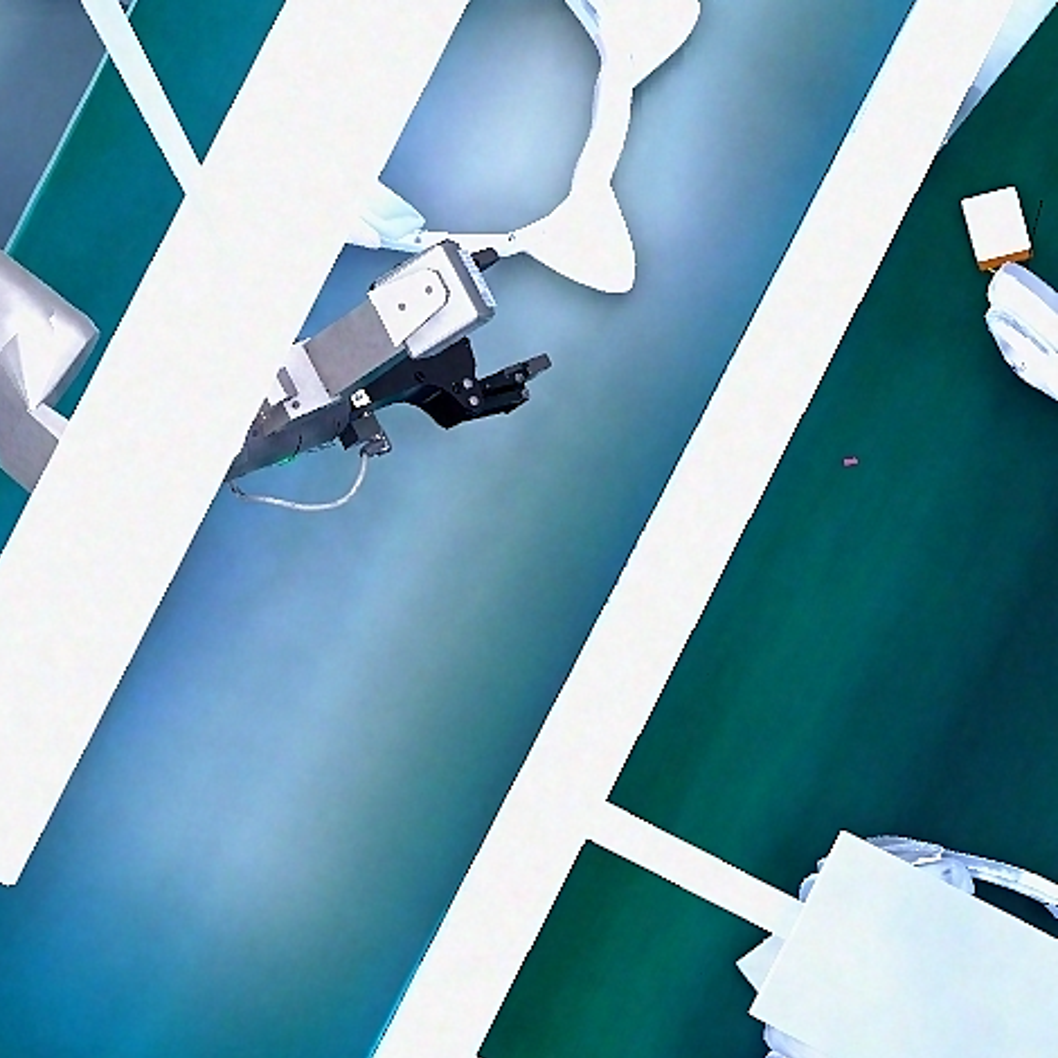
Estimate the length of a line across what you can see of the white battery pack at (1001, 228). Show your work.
True size ≈ 3.1 cm
Endpoints: (970, 237), (1023, 223)
Size in the image = √((1023 − 970)² + (237 − 223)²) = 55 px
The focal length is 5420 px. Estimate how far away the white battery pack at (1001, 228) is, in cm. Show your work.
Distance from the camera = focal length × true size / size in the image = 5420 × 3.1 / 55 = 305.5 cm
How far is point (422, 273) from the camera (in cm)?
278.2
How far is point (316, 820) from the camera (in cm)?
308.7
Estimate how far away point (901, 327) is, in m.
3.094
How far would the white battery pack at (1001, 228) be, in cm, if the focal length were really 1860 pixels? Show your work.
Distance from the camera = focal length × true size / size in the image = 1860 × 3.1 / 55 = 104.8 cm
